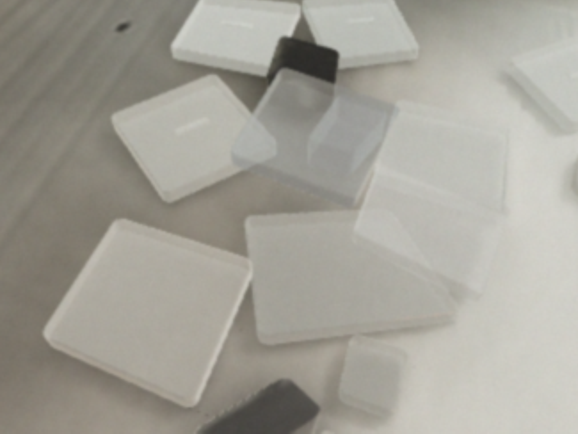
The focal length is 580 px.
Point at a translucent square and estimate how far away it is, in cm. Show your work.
Position in the image: (162, 308)
Edge pixels: (116, 375), (178, 236)
Apparent size = sqrt((178 - 116)**2 + (375 - 236)**2) = 152 px
Real size ~ 3.3 cm
Depth = focal length * real size / apparent size = 580 * 3.3 / 152 = 12.6 cm
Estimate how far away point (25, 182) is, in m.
0.148
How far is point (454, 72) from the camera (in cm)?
18.8
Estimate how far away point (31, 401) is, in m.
0.114
